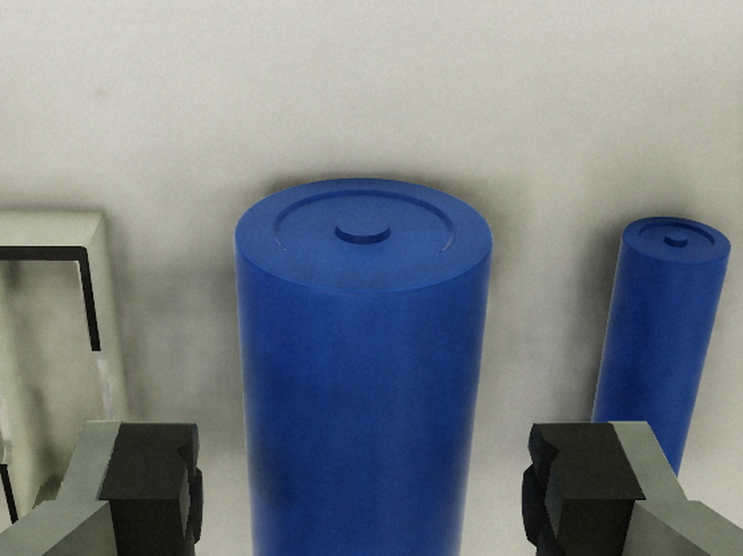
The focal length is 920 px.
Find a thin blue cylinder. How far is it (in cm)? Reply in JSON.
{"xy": [677, 285], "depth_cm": 12.3}
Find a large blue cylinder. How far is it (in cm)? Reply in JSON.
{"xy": [333, 418], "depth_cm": 11.2}
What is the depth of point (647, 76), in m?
0.123
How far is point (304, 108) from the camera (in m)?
0.125
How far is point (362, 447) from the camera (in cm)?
11.4
